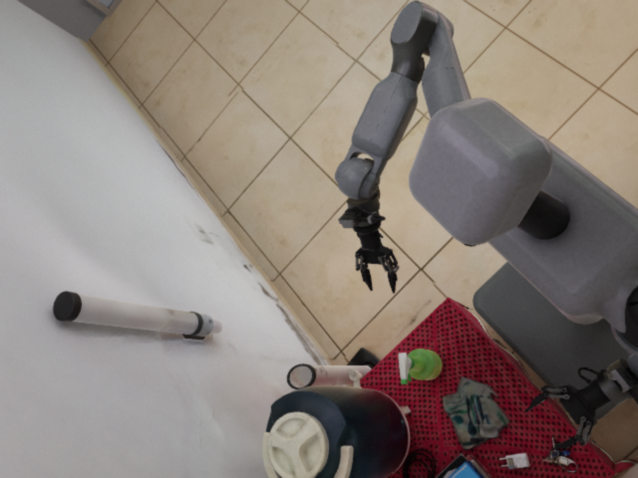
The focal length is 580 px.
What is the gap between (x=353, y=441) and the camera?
4.132ft

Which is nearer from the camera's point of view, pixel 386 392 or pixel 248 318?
pixel 386 392

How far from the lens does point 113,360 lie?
1.429 metres

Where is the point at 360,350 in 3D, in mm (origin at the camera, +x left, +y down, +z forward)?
(-178, 477, 2485)

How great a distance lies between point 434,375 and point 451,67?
0.820 metres

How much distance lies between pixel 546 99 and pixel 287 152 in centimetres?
123.4

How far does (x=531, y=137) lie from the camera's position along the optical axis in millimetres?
684

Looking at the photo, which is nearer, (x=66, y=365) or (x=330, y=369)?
(x=66, y=365)

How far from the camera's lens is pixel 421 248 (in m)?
2.492

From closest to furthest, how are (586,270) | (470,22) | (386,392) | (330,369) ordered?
(586,270) < (386,392) < (330,369) < (470,22)

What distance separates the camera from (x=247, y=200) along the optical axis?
9.788ft

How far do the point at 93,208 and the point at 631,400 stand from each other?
6.526 feet

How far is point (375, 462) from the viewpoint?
1.332m

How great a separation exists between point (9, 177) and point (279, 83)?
1.620 m

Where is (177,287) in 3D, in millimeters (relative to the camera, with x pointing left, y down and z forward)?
(492, 169, 2020)

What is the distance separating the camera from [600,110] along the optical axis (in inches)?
89.53

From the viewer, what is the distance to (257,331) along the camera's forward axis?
2233mm
